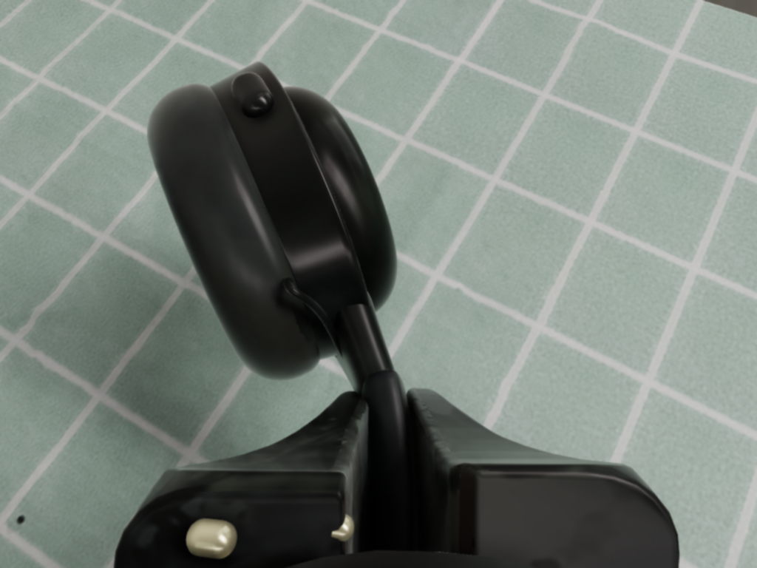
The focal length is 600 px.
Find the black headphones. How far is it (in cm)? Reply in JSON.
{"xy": [262, 196], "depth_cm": 10.9}
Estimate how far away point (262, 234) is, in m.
0.107
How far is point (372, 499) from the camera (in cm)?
10.9
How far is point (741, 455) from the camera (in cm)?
18.9
